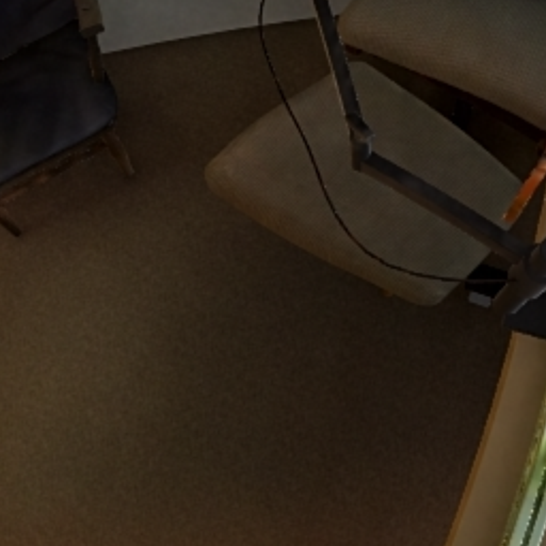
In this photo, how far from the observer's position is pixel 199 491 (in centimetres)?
159.7

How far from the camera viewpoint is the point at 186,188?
6.036ft

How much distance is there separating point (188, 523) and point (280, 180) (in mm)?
839

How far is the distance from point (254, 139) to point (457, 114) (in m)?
0.689

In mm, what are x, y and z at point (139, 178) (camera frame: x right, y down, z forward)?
(-364, -262, 1857)

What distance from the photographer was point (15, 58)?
1548mm

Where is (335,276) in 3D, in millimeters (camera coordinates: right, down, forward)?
(160, 8, 1746)

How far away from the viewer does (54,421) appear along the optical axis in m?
1.663

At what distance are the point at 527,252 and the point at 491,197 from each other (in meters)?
0.708

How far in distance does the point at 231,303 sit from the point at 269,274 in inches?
4.89

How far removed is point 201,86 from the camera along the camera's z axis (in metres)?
1.938

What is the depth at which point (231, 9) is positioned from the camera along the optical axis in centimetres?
201.8

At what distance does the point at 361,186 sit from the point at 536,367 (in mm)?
656

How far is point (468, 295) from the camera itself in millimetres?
1714

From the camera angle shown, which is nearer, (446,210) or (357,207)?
(446,210)

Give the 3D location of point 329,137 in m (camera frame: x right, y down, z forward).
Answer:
(0.120, -0.282, 1.418)

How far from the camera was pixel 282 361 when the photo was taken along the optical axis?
1.686 meters

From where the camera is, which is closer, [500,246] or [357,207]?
[500,246]

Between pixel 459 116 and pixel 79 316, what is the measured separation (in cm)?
115.5

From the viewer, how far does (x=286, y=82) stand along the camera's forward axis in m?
1.927
